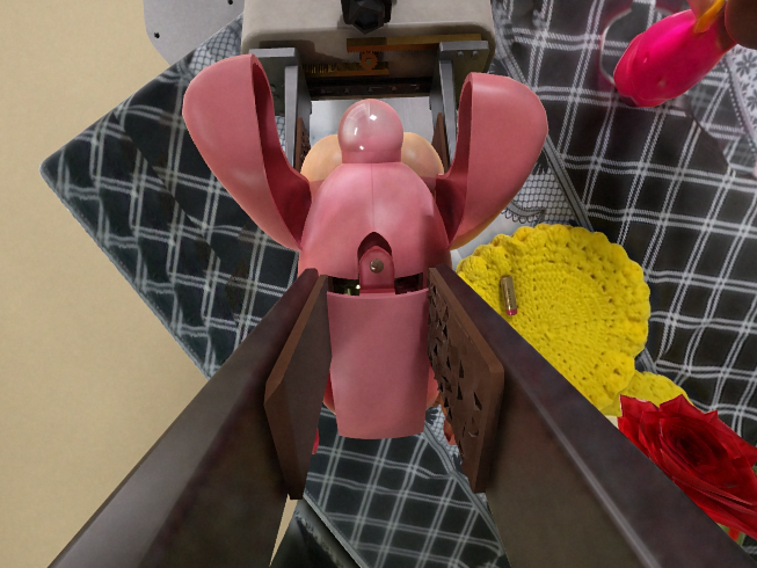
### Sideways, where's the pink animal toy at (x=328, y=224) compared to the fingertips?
15mm to the left or so.

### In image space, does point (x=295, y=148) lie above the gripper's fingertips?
Yes.

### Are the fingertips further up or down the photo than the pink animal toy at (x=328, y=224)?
In the photo, the fingertips appear further down.

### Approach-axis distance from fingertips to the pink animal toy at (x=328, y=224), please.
The pink animal toy at (x=328, y=224): 13mm.

